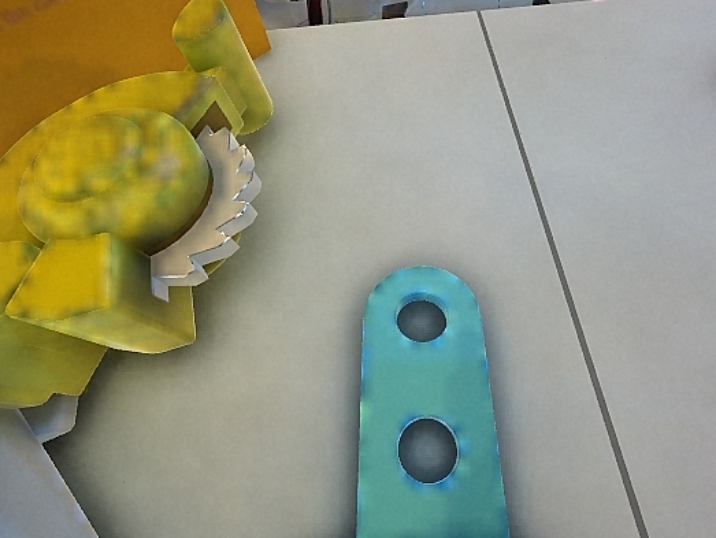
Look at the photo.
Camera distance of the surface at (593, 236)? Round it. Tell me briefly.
Roughly 12 centimetres.
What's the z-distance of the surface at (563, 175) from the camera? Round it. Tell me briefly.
Close to 13 centimetres.
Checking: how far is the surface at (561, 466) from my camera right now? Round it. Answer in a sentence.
I'd say 9 centimetres.
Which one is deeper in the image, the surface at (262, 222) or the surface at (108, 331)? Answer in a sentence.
It's the surface at (262, 222).
